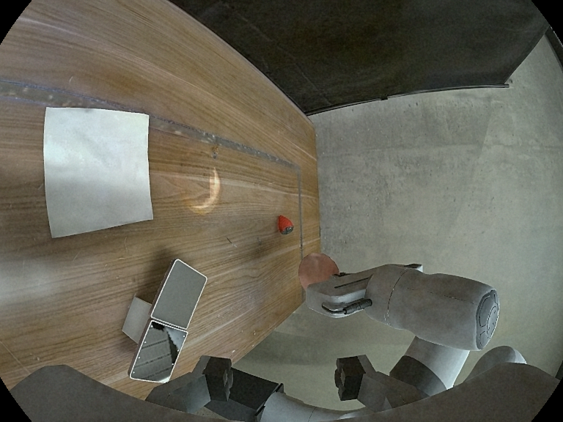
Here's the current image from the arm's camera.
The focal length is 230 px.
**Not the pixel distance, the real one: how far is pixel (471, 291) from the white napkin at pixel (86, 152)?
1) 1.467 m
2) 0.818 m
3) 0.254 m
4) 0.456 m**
4

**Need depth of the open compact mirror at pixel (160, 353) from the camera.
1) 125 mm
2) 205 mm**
2

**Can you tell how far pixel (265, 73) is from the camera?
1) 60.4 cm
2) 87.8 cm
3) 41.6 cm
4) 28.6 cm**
1

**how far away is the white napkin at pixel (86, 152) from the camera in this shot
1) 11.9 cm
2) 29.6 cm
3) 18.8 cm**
3

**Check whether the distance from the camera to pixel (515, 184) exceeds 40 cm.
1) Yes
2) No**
1

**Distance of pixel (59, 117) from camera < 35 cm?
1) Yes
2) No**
1

